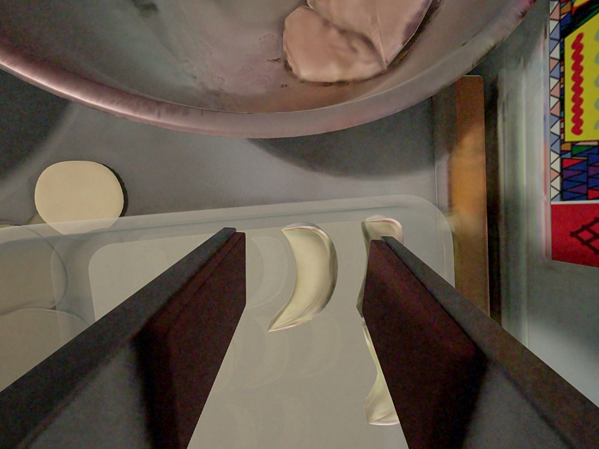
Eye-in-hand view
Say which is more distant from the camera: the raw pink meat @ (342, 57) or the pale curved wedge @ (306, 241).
the raw pink meat
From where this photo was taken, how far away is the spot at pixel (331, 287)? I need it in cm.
about 12.8 cm
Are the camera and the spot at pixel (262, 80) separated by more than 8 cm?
yep
